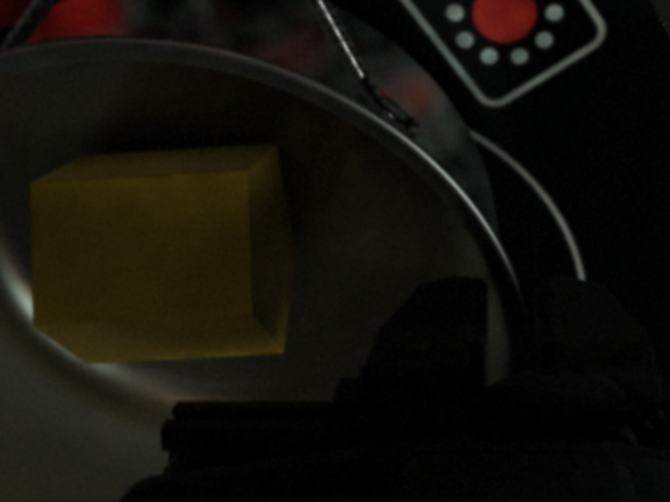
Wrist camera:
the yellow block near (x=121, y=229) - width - 5.0 cm
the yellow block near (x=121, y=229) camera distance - 20.5 cm
